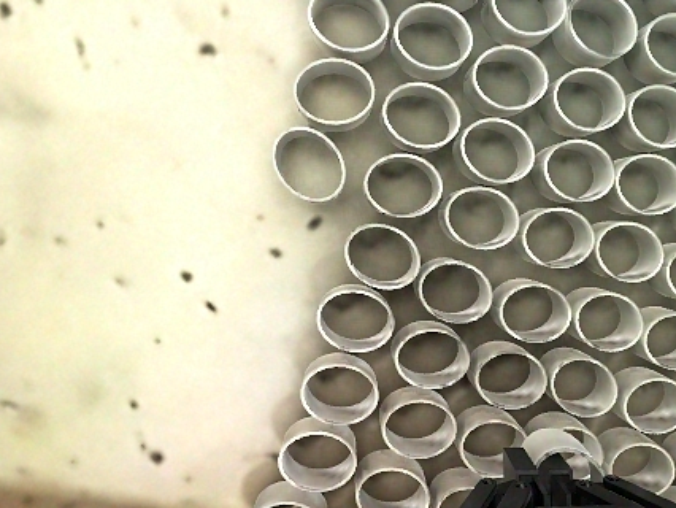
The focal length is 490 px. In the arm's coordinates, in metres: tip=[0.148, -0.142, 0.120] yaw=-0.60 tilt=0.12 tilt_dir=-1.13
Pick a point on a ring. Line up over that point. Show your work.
Ring: at (318, 7)
Where the gripper would land: (486, 412)
Error right in the picture ≈ -0.075 m
Error up in the picture ≈ 0.190 m
Picture right, in the arm's axes = (cos(yaw), sin(yaw)) = (cos(-0.60), sin(-0.60)) = (0.825, -0.565)
Picture up, in the arm's axes = (-sin(yaw), cos(yaw)) = (0.565, 0.825)
Move = error right · picture right + error up · picture up = -0.075 · (0.825, -0.565) + 0.190 · (0.565, 0.825) = (0.045, 0.199) m
Goal = tip + move = (0.148, -0.142) + (0.045, 0.199) = (0.193, 0.057) m
Distance to move = √(0.045² + 0.199²) = 0.204 m
Lined up before the move (within 0.02 m)? 0.204 ≥ 0.02, so no
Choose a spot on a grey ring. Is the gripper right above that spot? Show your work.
Grey ring: at (288, 132)
Where the gripper would land: (486, 412)
Error right in the picture ≈ -0.089 m
Error up in the picture ≈ 0.134 m
Picture right, in the arm's axes = (cos(yaw), sin(yaw)) = (cos(-0.60), sin(-0.60)) = (0.825, -0.565)
Picture up, in the arm's axes = (-sin(yaw), cos(yaw)) = (0.565, 0.825)
Move = error right · picture right + error up · picture up = -0.089 · (0.825, -0.565) + 0.134 · (0.565, 0.825) = (0.002, 0.161) m
Goal = tip + move = (0.148, -0.142) + (0.002, 0.161) = (0.150, 0.019) m
Distance to move = √(0.002² + 0.161²) = 0.161 m
Lined up (within 0.02 m)? 0.161 ≥ 0.02, so no
